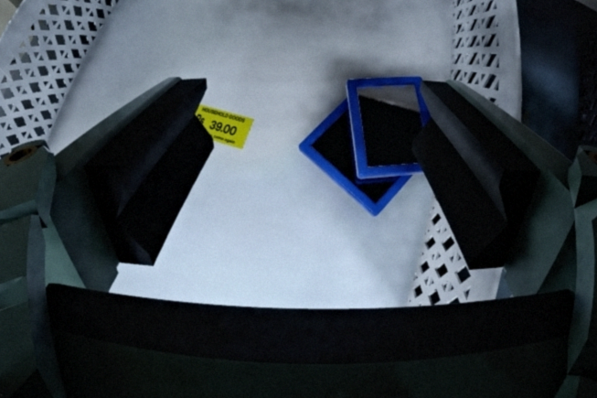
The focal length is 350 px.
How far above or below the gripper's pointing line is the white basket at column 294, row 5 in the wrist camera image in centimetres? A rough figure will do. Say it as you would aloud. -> up: two centimetres
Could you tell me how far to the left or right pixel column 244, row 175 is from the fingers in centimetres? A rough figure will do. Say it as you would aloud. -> left: four centimetres
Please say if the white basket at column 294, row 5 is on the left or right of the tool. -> left
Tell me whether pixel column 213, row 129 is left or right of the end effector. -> left
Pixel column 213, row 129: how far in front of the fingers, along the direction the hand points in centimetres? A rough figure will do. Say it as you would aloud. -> eight centimetres
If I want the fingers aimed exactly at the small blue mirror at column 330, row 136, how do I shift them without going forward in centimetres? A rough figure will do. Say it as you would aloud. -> right: one centimetre, down: four centimetres
